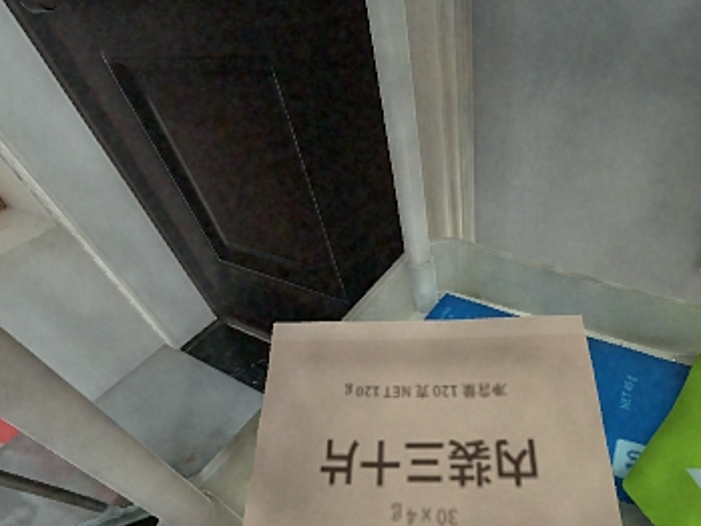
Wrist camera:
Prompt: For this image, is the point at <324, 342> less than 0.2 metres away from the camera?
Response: yes

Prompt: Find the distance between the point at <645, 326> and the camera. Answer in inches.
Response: ~7.6 inches

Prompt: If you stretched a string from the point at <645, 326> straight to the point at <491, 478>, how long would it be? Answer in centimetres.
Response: ~18.1 centimetres

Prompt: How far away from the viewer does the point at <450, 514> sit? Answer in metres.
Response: ~0.072 metres

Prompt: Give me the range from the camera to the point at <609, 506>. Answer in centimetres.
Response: ~6.8 centimetres

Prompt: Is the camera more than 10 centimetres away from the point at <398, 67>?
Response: yes

